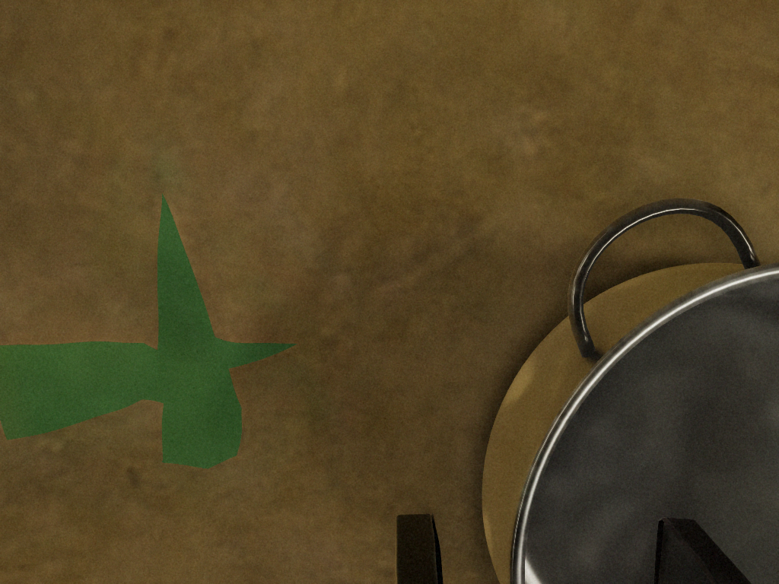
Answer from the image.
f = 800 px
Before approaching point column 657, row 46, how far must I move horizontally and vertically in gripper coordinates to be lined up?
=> right: 36 millimetres, up: 110 millimetres
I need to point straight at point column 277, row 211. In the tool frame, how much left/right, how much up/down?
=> left: 59 millimetres, up: 69 millimetres
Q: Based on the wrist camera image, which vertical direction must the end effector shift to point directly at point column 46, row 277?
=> up
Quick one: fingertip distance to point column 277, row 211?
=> ~100 millimetres
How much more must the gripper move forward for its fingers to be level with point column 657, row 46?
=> ~52 millimetres
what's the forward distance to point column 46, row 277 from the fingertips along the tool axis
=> ~35 millimetres
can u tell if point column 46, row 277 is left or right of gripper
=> left
